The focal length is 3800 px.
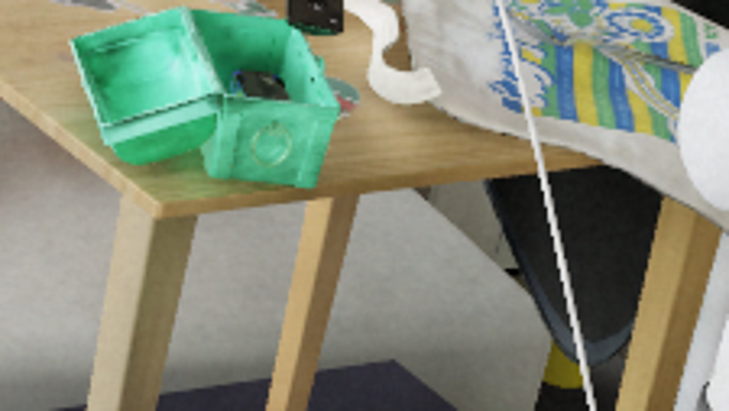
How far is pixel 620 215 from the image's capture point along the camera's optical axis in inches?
129.76

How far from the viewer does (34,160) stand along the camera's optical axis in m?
3.626

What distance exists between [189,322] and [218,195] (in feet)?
3.393

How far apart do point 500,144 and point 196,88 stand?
9.16 inches

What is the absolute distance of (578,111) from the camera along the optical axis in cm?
262.4

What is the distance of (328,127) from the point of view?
94.37 inches

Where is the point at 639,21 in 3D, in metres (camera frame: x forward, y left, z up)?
(2.817, -0.205, 0.137)

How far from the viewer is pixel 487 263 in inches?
144.00

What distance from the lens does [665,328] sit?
2.782 metres

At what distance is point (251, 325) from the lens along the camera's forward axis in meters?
3.431

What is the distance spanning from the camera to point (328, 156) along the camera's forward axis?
8.111ft

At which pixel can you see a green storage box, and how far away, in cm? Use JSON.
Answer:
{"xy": [173, 56], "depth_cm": 249.1}

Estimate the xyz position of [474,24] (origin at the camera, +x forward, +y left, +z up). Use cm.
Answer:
(273.1, -7.9, 13.1)
